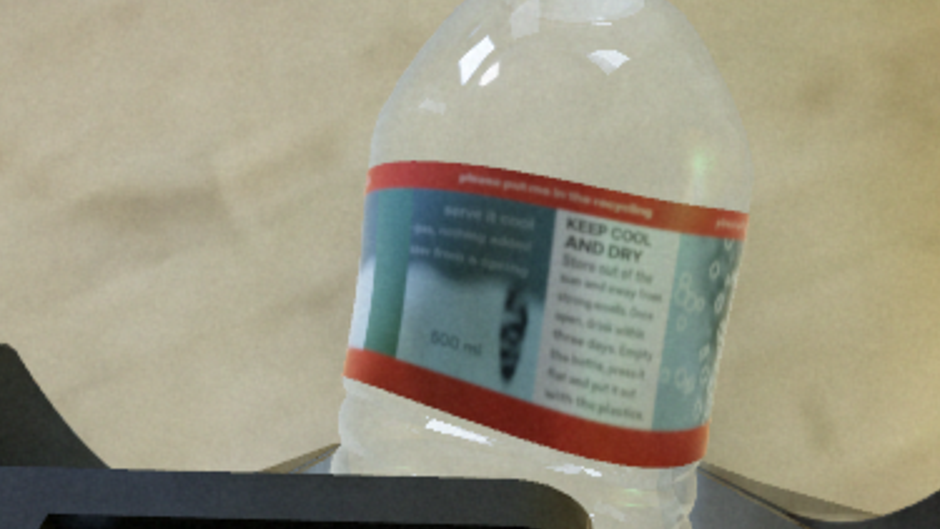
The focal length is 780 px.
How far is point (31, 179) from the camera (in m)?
0.208
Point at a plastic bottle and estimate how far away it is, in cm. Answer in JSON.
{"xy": [537, 307], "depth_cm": 11.7}
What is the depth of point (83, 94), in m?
0.210
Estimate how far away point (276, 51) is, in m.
0.209
